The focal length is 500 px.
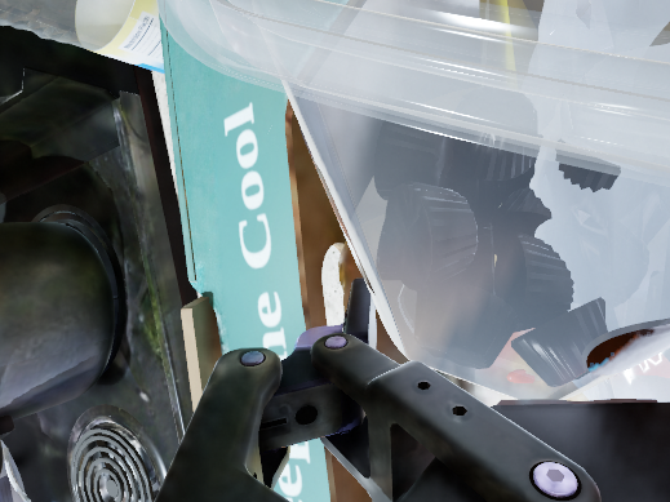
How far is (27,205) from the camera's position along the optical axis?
0.678 m

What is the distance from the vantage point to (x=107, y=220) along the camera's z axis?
0.598 metres

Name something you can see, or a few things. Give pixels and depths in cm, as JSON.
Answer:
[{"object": "dark pot", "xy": [53, 280], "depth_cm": 52.3}]

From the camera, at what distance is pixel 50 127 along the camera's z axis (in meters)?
0.615

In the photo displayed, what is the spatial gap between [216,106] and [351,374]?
0.366 ft

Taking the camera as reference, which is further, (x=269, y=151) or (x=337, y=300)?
(x=337, y=300)

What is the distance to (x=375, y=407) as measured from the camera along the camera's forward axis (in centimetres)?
9.4

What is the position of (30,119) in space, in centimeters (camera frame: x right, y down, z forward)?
(-35.0, -15.2, 59.3)

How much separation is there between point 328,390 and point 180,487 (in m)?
0.041

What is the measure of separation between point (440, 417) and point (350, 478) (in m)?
0.195

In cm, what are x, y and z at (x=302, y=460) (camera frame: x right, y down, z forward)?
(-1.0, 6.7, 16.1)

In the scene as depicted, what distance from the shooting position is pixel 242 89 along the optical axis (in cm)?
16.3

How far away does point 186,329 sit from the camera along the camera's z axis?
175 mm

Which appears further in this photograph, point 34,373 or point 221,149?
point 34,373

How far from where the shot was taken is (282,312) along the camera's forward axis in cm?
16.0

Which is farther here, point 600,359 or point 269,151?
point 269,151

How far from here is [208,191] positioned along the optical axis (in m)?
0.178

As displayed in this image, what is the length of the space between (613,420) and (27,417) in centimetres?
80.7
